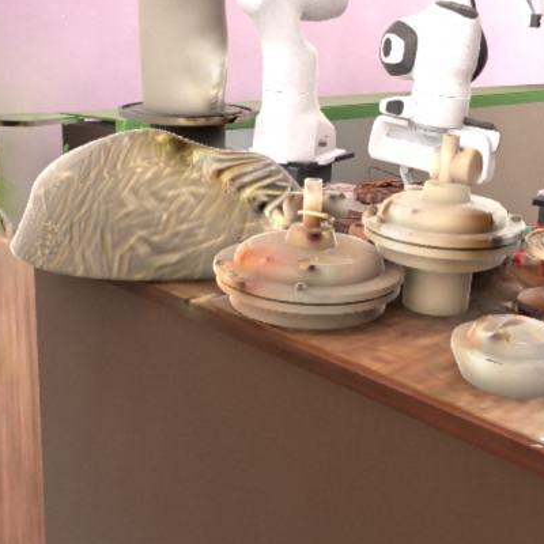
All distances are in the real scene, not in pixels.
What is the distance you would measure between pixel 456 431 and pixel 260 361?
225 millimetres

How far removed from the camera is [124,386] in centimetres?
97.3

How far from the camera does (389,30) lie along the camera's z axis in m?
1.23

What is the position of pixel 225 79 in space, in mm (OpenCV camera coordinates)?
(-56, -232, 961)

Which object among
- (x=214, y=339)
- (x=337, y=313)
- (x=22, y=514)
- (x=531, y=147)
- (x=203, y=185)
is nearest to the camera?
(x=337, y=313)

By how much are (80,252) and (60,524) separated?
0.47 metres

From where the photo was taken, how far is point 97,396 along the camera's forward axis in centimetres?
102.4

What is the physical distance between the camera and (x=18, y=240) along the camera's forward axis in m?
0.97

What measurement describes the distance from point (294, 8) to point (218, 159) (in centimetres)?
73.2

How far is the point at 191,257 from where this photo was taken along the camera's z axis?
88.5 cm

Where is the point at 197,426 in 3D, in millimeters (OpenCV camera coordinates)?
(-79, 165, 877)

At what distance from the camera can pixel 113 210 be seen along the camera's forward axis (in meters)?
0.89

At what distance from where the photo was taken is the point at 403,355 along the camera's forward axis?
71.2 cm

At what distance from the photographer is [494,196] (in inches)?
108.51

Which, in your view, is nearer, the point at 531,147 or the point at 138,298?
the point at 138,298

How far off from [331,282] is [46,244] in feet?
1.16

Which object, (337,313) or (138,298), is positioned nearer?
(337,313)

